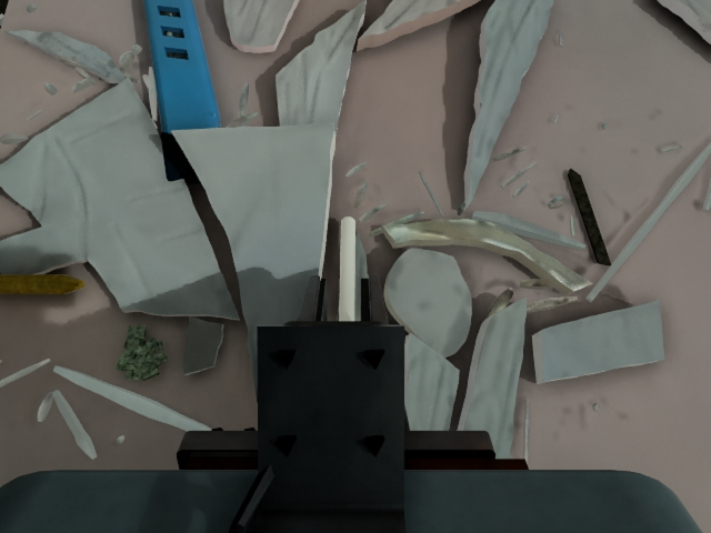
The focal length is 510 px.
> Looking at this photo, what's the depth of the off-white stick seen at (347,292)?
23.1 cm
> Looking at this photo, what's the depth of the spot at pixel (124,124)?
26.1 cm
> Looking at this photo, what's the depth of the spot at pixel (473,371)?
22.6 cm
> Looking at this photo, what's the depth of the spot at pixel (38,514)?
9.9 cm
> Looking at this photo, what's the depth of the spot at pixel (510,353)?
22.5 cm
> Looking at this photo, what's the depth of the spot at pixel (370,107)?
27.8 cm
